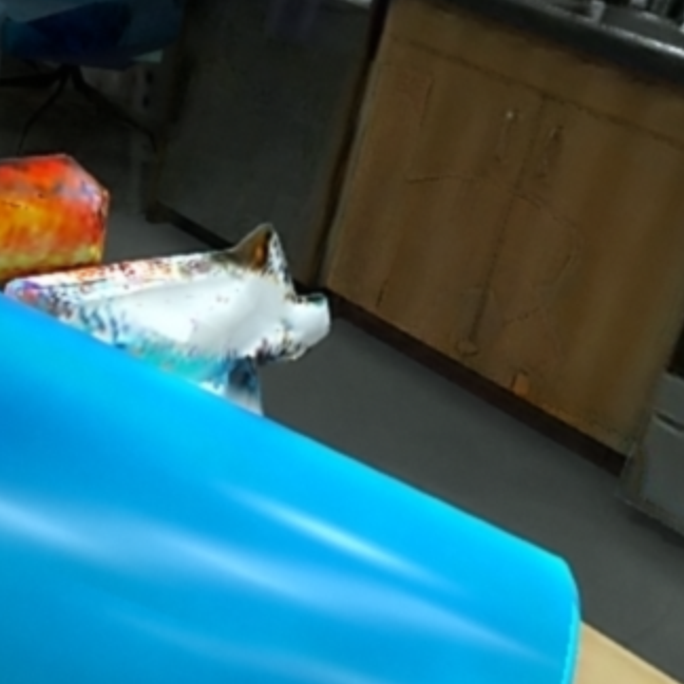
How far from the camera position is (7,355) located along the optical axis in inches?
6.89

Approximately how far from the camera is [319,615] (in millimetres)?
165

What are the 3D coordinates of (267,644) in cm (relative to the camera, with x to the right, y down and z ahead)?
(-1.0, 3.9, 16.2)

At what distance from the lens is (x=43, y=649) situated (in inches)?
6.22

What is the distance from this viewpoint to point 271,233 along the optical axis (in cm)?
36.5

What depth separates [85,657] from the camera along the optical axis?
0.16 m

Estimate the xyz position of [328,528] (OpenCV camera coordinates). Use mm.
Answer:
(-2, 25, 173)

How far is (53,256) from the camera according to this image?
1.298 feet

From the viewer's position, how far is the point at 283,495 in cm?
17.5

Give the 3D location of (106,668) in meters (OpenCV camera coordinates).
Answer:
(-0.030, 0.041, 0.159)

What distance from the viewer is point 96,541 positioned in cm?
16.2

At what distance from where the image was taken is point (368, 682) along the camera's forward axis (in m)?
0.16
